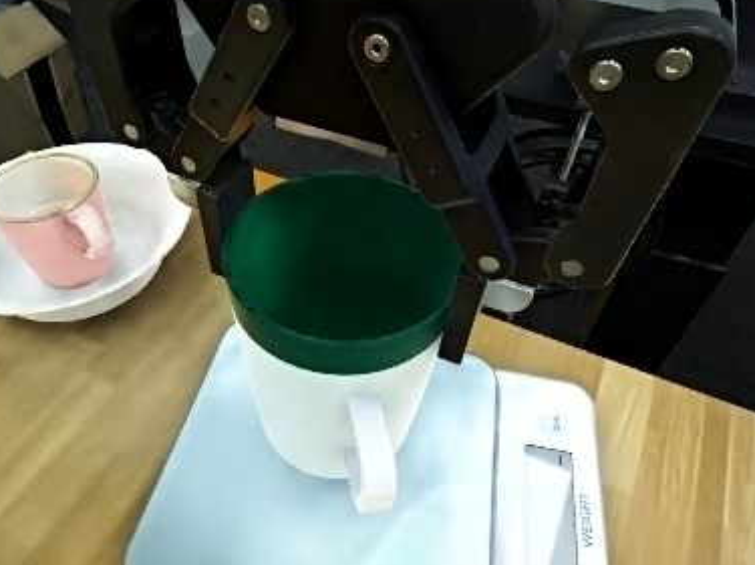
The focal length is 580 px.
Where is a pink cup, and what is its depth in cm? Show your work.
Location: (49, 240)
Edge pixels: (19, 161), (102, 275)
Size in the image = sqrt((102 - 19)**2 + (275 - 161)**2) = 141 px
Actual size ~ 8.5 cm
Depth = focal length * actual size / size in the image = 580 * 8.5 / 141 = 35.0 cm
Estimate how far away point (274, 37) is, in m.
0.12
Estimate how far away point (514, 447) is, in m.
0.28
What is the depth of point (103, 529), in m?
0.27
